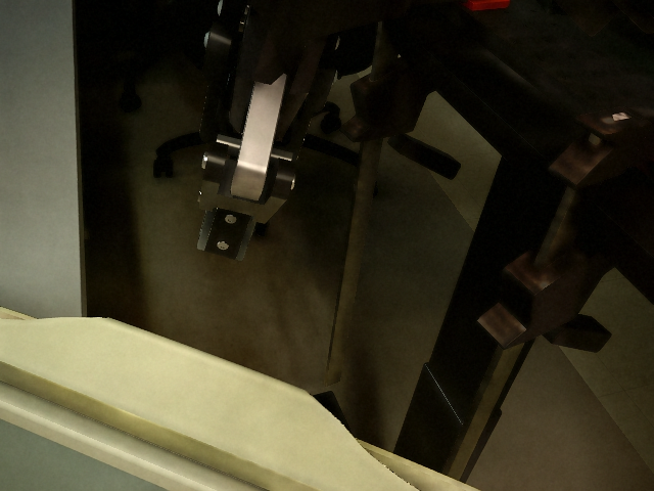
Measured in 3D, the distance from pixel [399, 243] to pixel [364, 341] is 36 centimetres.
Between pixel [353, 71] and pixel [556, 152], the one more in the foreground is pixel [556, 152].
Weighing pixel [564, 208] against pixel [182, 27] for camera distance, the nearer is pixel [564, 208].
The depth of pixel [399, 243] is 163 centimetres.
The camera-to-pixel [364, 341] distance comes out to 136 centimetres.
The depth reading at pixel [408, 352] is 135 centimetres.
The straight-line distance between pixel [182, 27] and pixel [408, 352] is 91 centimetres.
